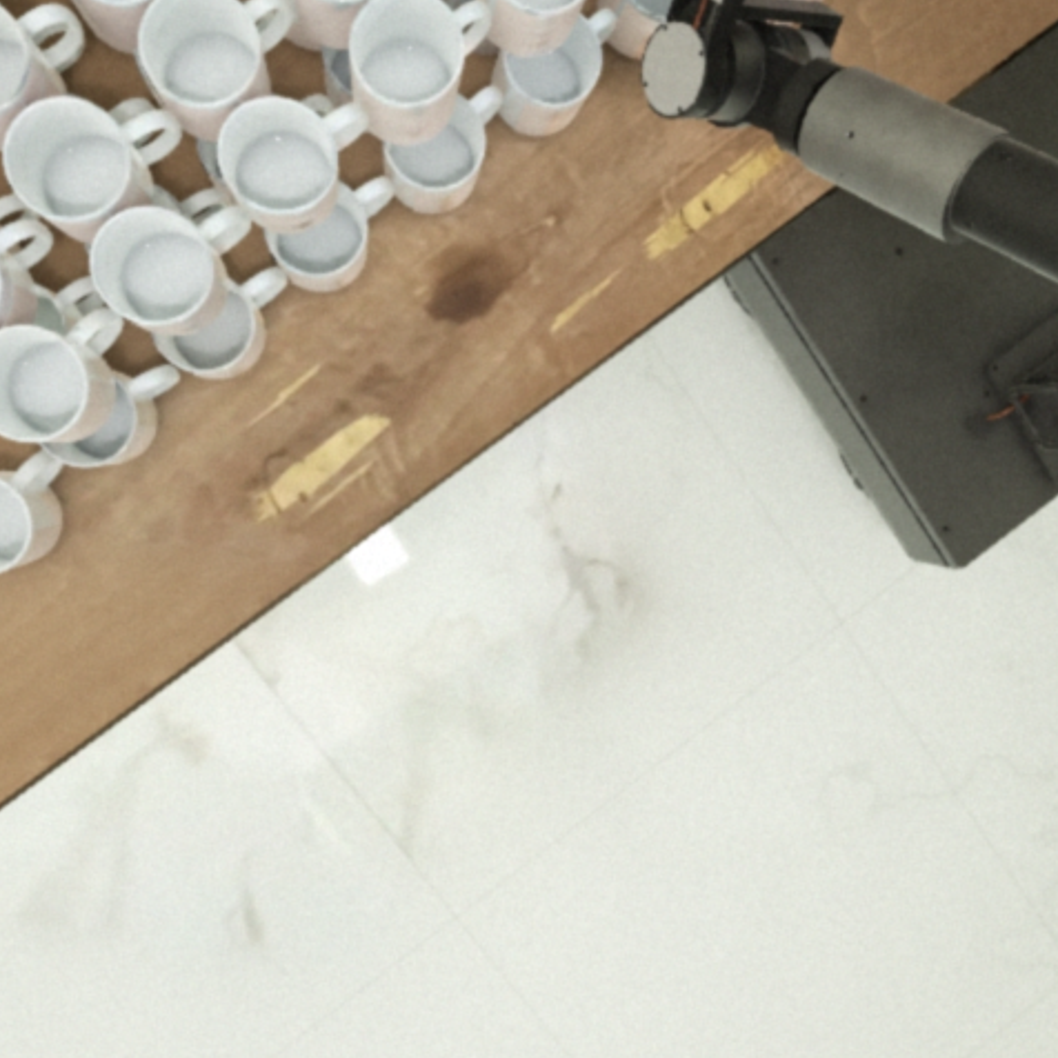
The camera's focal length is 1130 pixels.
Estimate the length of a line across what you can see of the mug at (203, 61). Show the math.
Real size ≈ 8.6 cm
Opposite edges: (140, 56), (266, 67)
Apparent size = √((266 − 140)² + (67 − 56)²) = 126 px
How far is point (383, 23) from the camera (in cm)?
85.3
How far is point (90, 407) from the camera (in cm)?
82.8
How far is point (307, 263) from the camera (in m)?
1.002
